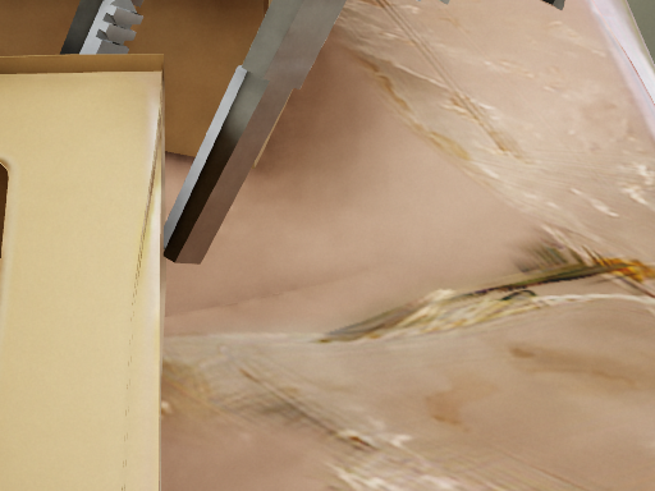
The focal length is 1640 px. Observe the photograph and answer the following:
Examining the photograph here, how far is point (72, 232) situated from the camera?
12.48 inches

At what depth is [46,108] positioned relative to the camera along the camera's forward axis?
34.6cm

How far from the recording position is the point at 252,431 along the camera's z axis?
16.86 inches

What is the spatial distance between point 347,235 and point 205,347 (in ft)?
0.276

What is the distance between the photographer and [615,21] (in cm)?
70.3

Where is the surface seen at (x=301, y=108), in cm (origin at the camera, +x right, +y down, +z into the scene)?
(-0.9, -4.8, 57.5)

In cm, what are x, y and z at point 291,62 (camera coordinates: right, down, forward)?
(-0.8, -4.0, 35.4)

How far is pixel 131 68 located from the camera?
35.8cm

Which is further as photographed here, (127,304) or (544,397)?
(544,397)

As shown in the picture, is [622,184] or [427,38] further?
[427,38]

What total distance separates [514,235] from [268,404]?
0.405 ft

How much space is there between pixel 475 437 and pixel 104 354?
17.2 cm

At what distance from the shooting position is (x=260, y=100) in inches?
13.83

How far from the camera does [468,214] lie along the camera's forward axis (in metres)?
0.532

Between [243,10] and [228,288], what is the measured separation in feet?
0.276

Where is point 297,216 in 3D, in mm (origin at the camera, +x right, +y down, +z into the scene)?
(-10, -9, 519)

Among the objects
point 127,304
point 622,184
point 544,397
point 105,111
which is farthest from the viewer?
point 622,184

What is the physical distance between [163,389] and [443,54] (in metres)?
0.233

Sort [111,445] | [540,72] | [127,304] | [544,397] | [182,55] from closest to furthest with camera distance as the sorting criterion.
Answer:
[111,445] → [127,304] → [544,397] → [182,55] → [540,72]

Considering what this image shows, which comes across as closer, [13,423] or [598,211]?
[13,423]

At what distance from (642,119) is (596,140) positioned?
24 millimetres

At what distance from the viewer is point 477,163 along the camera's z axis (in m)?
0.560

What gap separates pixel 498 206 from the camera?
538 millimetres
